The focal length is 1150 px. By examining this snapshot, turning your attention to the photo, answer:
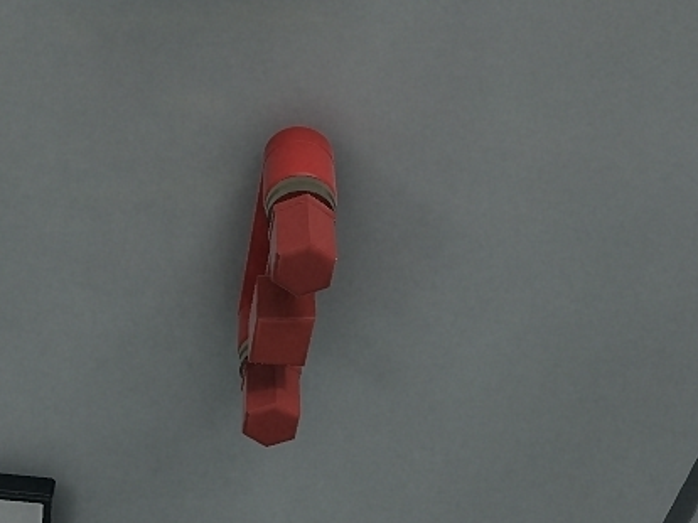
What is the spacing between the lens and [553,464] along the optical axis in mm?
255

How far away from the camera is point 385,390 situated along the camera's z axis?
0.784 ft

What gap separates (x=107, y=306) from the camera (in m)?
0.221

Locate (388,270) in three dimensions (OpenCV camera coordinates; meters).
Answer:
(0.007, 0.002, 0.220)

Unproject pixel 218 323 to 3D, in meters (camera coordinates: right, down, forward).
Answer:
(-0.026, 0.012, 0.225)

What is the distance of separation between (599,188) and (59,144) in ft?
0.319

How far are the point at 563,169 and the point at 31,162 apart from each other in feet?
0.312

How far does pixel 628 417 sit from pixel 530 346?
3.1 cm

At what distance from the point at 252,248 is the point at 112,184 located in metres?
0.028

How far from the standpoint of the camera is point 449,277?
0.222 m

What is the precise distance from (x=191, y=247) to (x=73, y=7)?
52 millimetres

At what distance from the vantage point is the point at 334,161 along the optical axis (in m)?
0.204

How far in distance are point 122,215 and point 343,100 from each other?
0.046 meters

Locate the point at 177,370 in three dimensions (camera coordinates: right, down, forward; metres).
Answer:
(-0.035, 0.022, 0.232)

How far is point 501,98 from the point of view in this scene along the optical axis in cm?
19.9

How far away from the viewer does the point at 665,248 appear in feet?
0.724

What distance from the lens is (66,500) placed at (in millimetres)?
254

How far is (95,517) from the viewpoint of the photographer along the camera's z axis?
25.8cm
